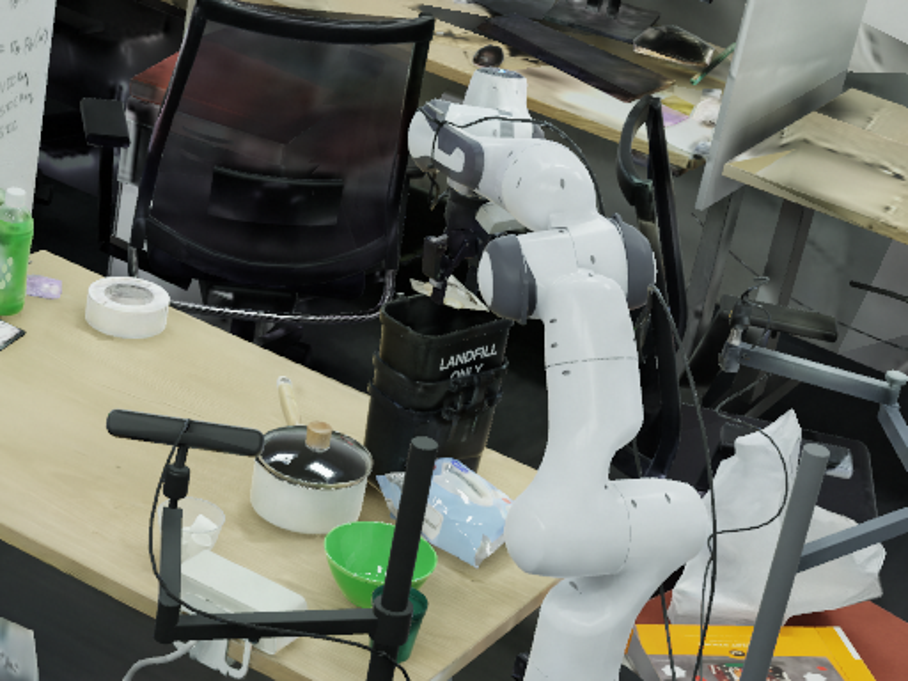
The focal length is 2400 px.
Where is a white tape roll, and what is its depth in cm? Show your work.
Pixel: (130, 297)
Edge pixels: (87, 301), (166, 313)
Span in pixels = √((166 - 87)² + (313 - 301)²) = 80 px
Physical span ≈ 12.8 cm
Depth = focal length × physical span / span in pixels = 2400 × 12.8 / 80 = 384.0 cm
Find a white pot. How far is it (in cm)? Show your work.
Pixel: (289, 502)
Edge pixels: (250, 490), (361, 510)
Span in pixels = √((361 - 250)² + (510 - 490)²) = 113 px
Physical span ≈ 16.2 cm
Depth = focal length × physical span / span in pixels = 2400 × 16.2 / 113 = 344.1 cm
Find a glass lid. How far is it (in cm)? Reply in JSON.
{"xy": [337, 454], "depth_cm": 342.2}
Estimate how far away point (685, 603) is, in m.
3.692
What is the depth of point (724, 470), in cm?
377.4
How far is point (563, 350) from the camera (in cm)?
281.4
